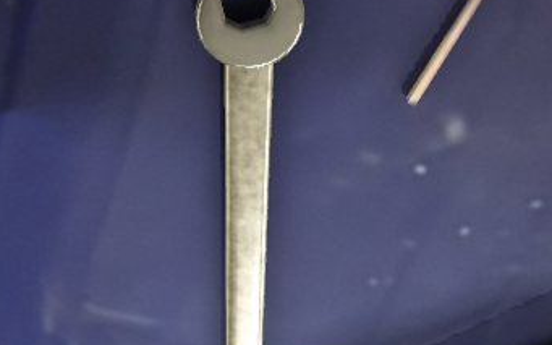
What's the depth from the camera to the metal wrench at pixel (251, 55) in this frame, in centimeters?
Maybe 18.4 centimeters.
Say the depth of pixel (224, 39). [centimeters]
Close to 18.1 centimeters.
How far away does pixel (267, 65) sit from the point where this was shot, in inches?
About 7.3 inches.
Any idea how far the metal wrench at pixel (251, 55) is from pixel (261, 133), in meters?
Around 0.018 meters, point to point.
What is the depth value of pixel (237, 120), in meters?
Roughly 0.191 meters from the viewpoint.
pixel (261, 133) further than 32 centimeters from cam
nope
